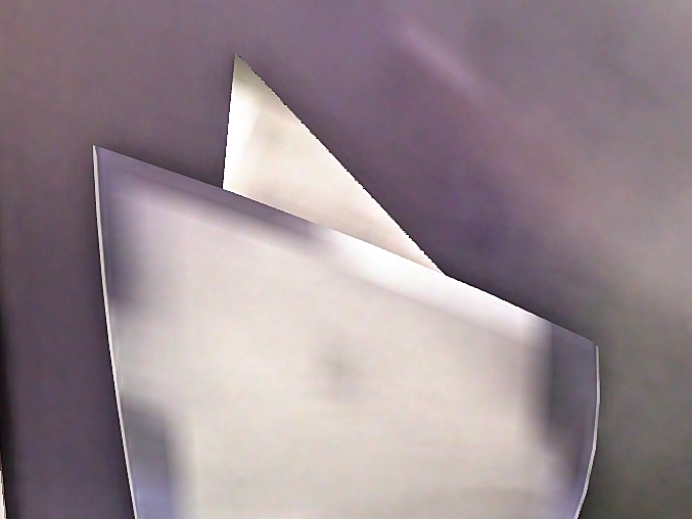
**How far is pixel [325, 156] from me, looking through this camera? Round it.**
I'd estimate 9 centimetres.

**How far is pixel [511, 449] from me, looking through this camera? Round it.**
I'd estimate 10 centimetres.

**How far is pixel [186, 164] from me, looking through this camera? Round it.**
I'd estimate 9 centimetres.

